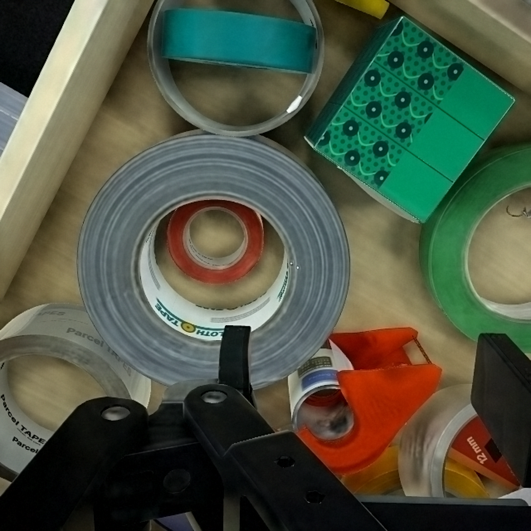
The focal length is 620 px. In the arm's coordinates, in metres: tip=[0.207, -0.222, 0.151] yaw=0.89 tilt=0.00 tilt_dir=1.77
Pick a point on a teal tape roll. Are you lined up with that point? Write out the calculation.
Teal tape roll: pixel (261, 52)
Where the gripper would land: (317, 231)
Error right in the image ≈ -0.030 m
Error up in the image ≈ 0.083 m
Image right, in the arm's axes = (cos(yaw), sin(yaw)) = (cos(0.89), sin(0.89)) = (0.629, 0.777)
Image up, in the arm's axes = (-sin(yaw), cos(yaw)) = (-0.777, 0.629)
Move = error right · image right + error up · image up = -0.030 · (0.629, 0.777) + 0.083 · (-0.777, 0.629) = (-0.083, 0.029) m
Target = tip + move = (0.207, -0.222) + (-0.083, 0.029) = (0.124, -0.193) m
Length of the move = √((-0.083)² + 0.029²) = 0.088 m
Lined up (within 0.02 m)? 0.088 ≥ 0.02, so no
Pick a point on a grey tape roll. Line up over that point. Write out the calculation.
Grey tape roll: pixel (168, 326)
Where the gripper would land: (317, 231)
Error right in the image ≈ -0.075 m
Error up in the image ≈ -0.053 m
Image right, in the arm's axes = (cos(yaw), sin(yaw)) = (cos(0.89), sin(0.89)) = (0.629, 0.777)
Image up, in the arm's axes = (-sin(yaw), cos(yaw)) = (-0.777, 0.629)
Move = error right · image right + error up · image up = -0.075 · (0.629, 0.777) + (-0.053) · (-0.777, 0.629) = (-0.006, -0.092) m
Target = tip + move = (0.207, -0.222) + (-0.006, -0.092) = (0.201, -0.314) m
Length of the move = √((-0.006)² + (-0.092)²) = 0.092 m
Lined up before the move (within 0.02 m)? 0.092 ≥ 0.02, so no
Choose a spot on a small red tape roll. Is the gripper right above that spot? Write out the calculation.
Small red tape roll: pixel (182, 240)
Where the gripper would land: (317, 231)
Error right in the image ≈ -0.071 m
Error up in the image ≈ -0.014 m
Image right, in the arm's axes = (cos(yaw), sin(yaw)) = (cos(0.89), sin(0.89)) = (0.629, 0.777)
Image up, in the arm's axes = (-sin(yaw), cos(yaw)) = (-0.777, 0.629)
Move = error right · image right + error up · image up = -0.071 · (0.629, 0.777) + (-0.014) · (-0.777, 0.629) = (-0.034, -0.064) m
Target = tip + move = (0.207, -0.222) + (-0.034, -0.064) = (0.173, -0.286) m
Length of the move = √((-0.034)² + (-0.064)²) = 0.072 m
Lined up (within 0.02 m)? 0.072 ≥ 0.02, so no
